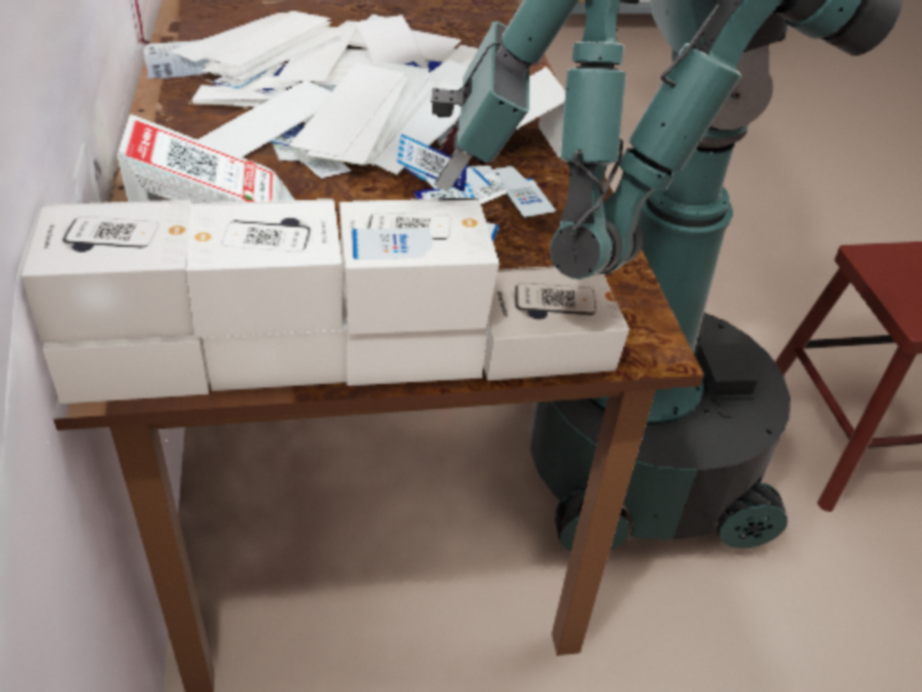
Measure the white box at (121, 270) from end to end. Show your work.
Physical span ≈ 15.9 cm
Endpoints: (21, 274), (185, 269)
Apparent span = √((185 - 21)² + (274 - 269)²) = 164 px
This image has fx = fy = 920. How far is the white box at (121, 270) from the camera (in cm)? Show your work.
Distance = focal length · physical span / apparent span = 920 · 15.9 / 164 = 89.2 cm
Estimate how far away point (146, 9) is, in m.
1.824
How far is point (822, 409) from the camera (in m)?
2.180
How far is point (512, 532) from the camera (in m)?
1.862
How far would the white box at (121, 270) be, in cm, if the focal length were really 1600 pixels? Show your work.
Distance = focal length · physical span / apparent span = 1600 · 15.9 / 164 = 155.1 cm
